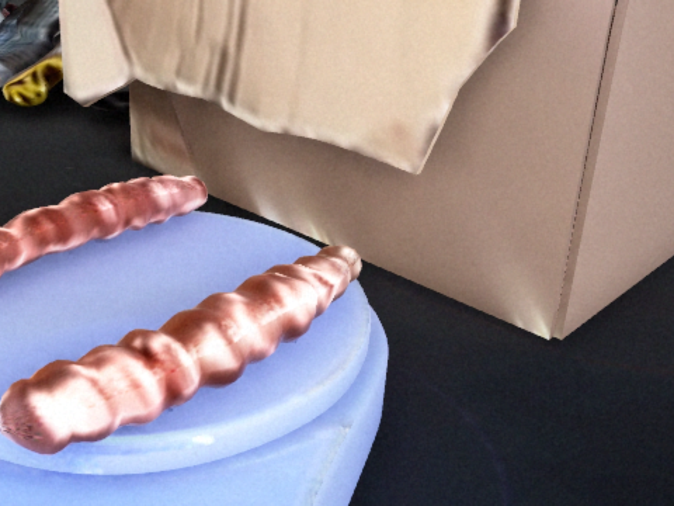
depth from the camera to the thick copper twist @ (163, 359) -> About 221 mm from the camera.
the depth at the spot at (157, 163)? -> Depth: 474 mm.
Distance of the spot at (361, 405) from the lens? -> Its depth is about 260 mm.
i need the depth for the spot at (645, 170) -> 366 mm or so.
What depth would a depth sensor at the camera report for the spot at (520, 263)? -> Roughly 350 mm.
